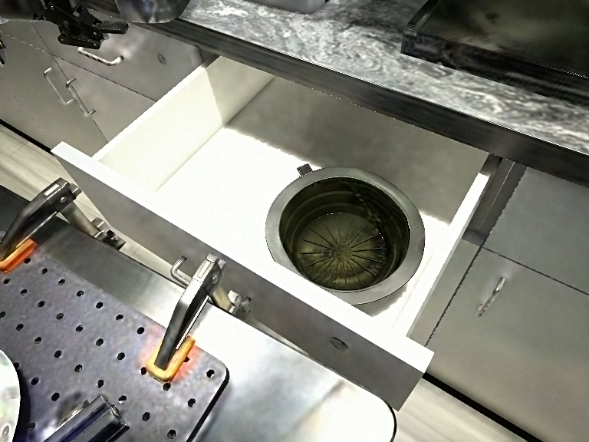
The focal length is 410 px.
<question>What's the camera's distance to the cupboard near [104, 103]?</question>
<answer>approx. 96.0 centimetres</answer>
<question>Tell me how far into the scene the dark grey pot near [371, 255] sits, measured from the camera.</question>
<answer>approx. 53.6 centimetres</answer>
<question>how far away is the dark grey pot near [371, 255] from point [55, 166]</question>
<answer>approx. 148.0 centimetres</answer>
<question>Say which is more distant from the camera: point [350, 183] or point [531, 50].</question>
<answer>point [350, 183]</answer>
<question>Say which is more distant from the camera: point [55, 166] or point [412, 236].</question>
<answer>point [55, 166]</answer>
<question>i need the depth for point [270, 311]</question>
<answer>approx. 45.8 centimetres</answer>
